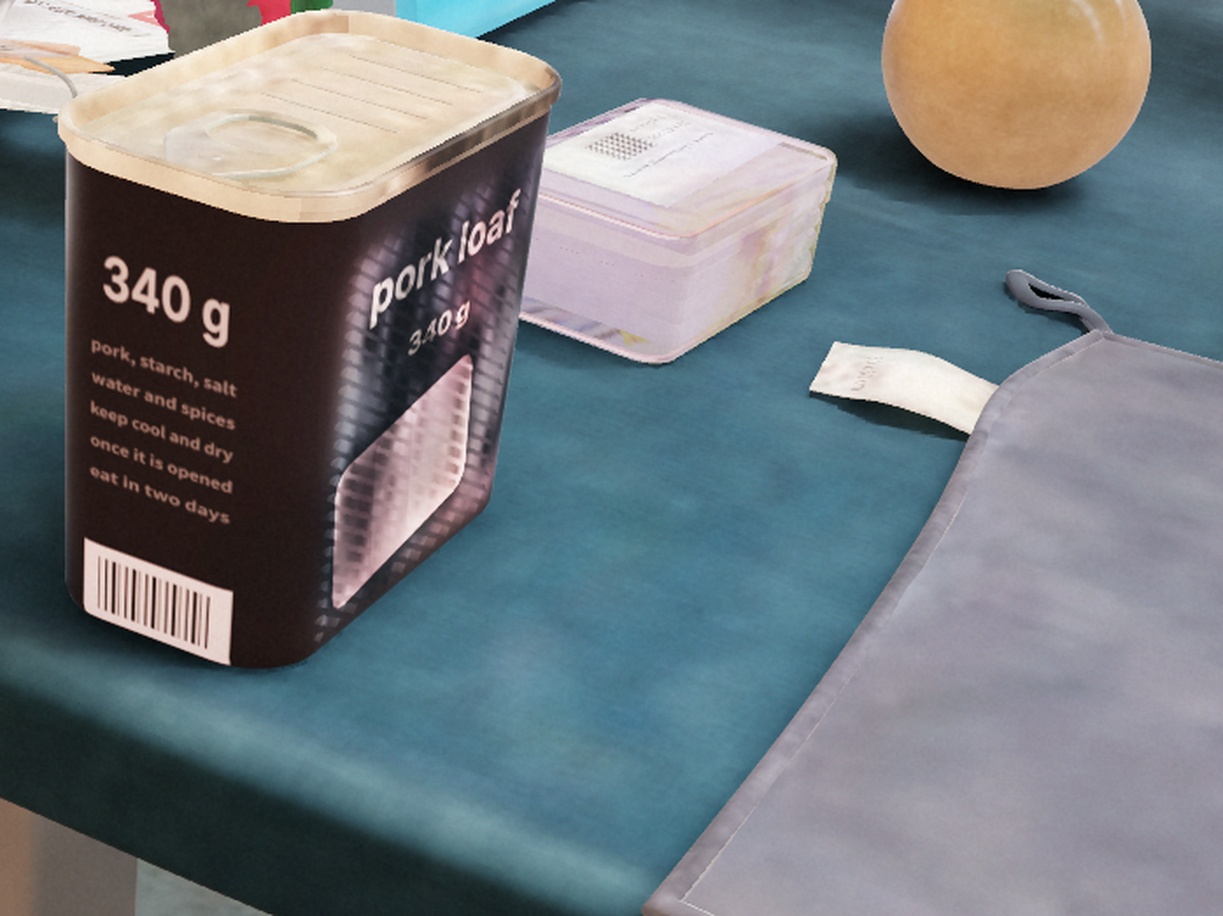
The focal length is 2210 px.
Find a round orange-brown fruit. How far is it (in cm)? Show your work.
Pixel: (976, 32)
Edges: (886, 26), (1145, 91)
Size in the image = √((1145 − 886)² + (91 − 26)²) = 267 px
Physical size ≈ 7.3 cm
Depth = focal length × physical size ÷ size in the image = 2210 × 7.3 ÷ 267 = 60.4 cm
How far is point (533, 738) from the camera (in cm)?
36.0
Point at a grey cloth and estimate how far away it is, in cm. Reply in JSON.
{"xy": [1080, 794], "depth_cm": 36.3}
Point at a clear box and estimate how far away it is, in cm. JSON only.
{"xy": [703, 239], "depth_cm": 47.9}
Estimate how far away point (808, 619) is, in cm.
40.5
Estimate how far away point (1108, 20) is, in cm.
59.4
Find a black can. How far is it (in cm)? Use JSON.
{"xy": [296, 380], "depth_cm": 33.6}
